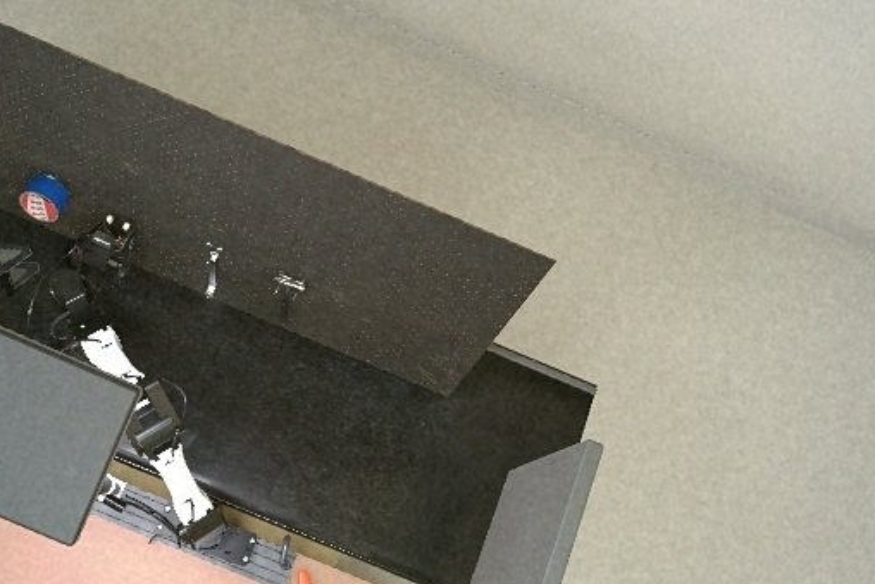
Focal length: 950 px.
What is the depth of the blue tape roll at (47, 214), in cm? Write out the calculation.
Actual size ≈ 8.1 cm
Edge pixels: (25, 186), (61, 210)
Size in pixels = √((61 - 25)² + (210 - 186)²) = 43 px
Distance = focal length · actual size / size in pixels = 950 · 8.1 / 43 = 179.0 cm
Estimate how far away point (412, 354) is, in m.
2.006
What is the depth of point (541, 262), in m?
1.605
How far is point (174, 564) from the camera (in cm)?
194.6
